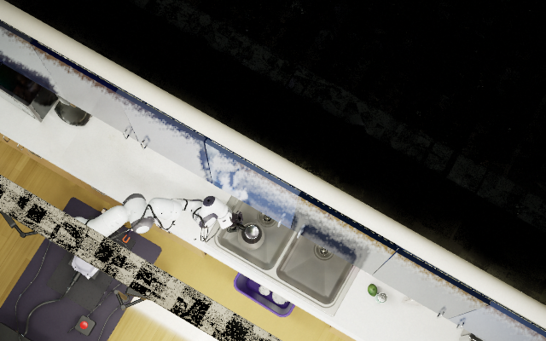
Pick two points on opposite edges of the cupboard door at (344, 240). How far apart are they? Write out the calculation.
Real size ≈ 45.4 cm
Edges: (295, 212), (383, 262)
Size in pixels = √((383 - 295)² + (262 - 212)²) = 101 px
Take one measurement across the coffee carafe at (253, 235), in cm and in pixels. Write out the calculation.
Real size ≈ 14.8 cm
Edges: (238, 237), (264, 235)
Size in pixels = √((264 - 238)² + (237 - 235)²) = 26 px
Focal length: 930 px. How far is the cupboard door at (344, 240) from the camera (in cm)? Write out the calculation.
Distance = focal length · real size / size in pixels = 930 · 45.4 / 101 = 418.0 cm
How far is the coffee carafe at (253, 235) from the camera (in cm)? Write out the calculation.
Distance = focal length · real size / size in pixels = 930 · 14.8 / 26 = 529.4 cm
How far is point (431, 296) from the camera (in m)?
4.245
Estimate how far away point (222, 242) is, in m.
5.301
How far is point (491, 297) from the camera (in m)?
3.738
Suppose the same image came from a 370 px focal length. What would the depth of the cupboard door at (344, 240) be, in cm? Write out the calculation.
Distance = focal length · real size / size in pixels = 370 · 45.4 / 101 = 166.3 cm
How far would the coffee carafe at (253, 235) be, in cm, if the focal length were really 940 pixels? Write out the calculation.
Distance = focal length · real size / size in pixels = 940 · 14.8 / 26 = 535.1 cm
